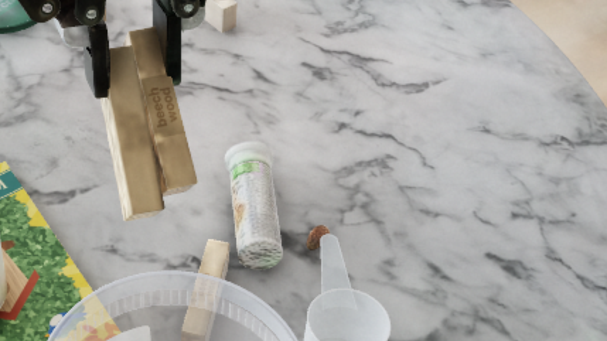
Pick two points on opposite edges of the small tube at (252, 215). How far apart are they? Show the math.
True span ~ 2.8 cm
Opposite edges: (235, 218), (277, 212)
Span in the image = sqrt((277 - 235)**2 + (218 - 212)**2) = 42 px
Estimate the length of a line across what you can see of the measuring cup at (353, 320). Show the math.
True span ~ 4.7 cm
Opposite edges: (307, 312), (390, 328)
Span in the image = sqrt((390 - 307)**2 + (328 - 312)**2) = 85 px
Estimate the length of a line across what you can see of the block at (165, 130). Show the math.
True span ~ 7.6 cm
Opposite edges: (138, 29), (182, 192)
Span in the image = sqrt((182 - 138)**2 + (192 - 29)**2) = 169 px
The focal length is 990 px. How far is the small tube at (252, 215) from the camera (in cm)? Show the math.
Depth = focal length * true span / span in the image = 990 * 2.8 / 42 = 66.0 cm
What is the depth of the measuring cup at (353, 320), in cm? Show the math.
Depth = focal length * true span / span in the image = 990 * 4.7 / 85 = 54.7 cm
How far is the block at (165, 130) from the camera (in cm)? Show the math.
Depth = focal length * true span / span in the image = 990 * 7.6 / 169 = 44.5 cm
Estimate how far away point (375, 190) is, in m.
0.697
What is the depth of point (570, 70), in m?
0.796
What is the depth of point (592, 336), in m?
0.609
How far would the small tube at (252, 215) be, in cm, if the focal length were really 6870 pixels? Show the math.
Depth = focal length * true span / span in the image = 6870 * 2.8 / 42 = 458.0 cm
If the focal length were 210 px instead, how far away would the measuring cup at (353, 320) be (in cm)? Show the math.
Depth = focal length * true span / span in the image = 210 * 4.7 / 85 = 11.6 cm
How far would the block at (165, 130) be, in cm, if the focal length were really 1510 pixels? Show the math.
Depth = focal length * true span / span in the image = 1510 * 7.6 / 169 = 67.9 cm
